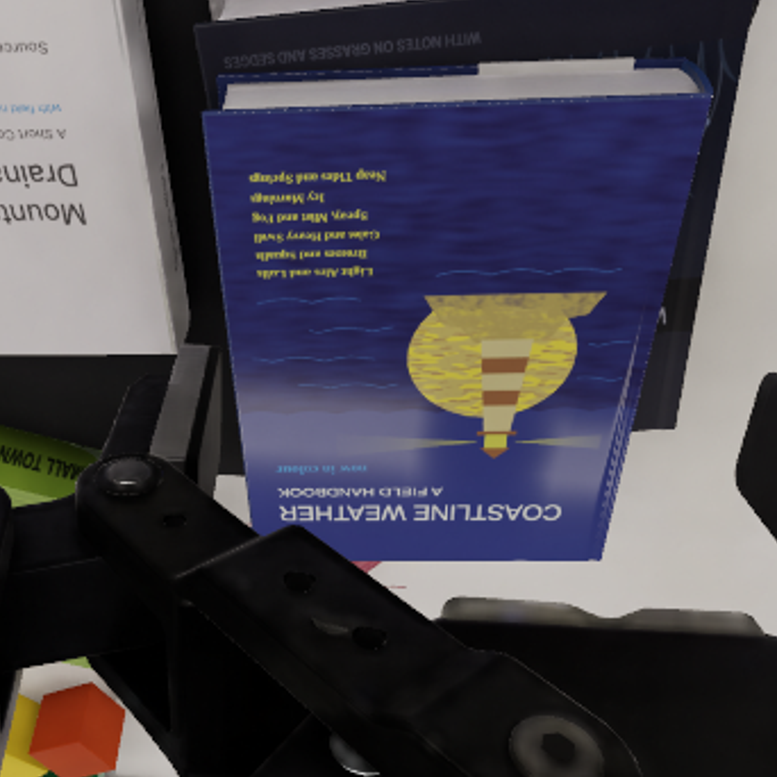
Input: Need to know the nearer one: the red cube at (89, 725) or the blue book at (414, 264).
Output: blue book
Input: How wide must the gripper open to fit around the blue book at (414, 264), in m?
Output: 0.181
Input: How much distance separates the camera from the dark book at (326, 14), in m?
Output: 0.357
